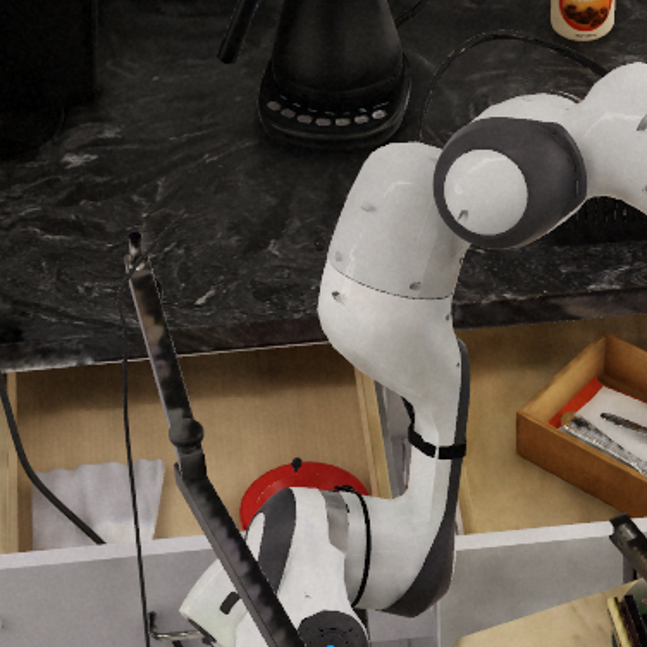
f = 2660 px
Depth reading at the black kettle seen at (341, 67)?
A) 1.7 m
B) 1.0 m
C) 2.8 m
=> C
How far is it from the point at (52, 64) over to the black kettle seen at (341, 67)?
A) 0.3 m
B) 0.1 m
C) 0.5 m
D) 0.2 m
=> A
Camera-to-point at (597, 66) range?
A) 0.5 m
B) 4.9 m
C) 2.3 m
D) 1.1 m
=> C
Looking at this photo, what's the depth of the point at (52, 64)?
A) 1.3 m
B) 2.9 m
=> B
From the camera's point of view, is the point at (326, 159) more than 1 m away?
A) No
B) Yes
=> B
How far does the point at (258, 257) lie from the point of view of this shot?
A) 11.2 m
B) 2.7 m
C) 1.4 m
D) 5.5 m
=> B
Tell me how far into the scene the point at (31, 623) sits, measured from the camera.
A) 2.6 m
B) 7.9 m
C) 13.8 m
D) 4.5 m
=> A
what is distance of the point at (558, 427) to the camera
A) 1.5 m
B) 4.9 m
C) 2.7 m
=> C
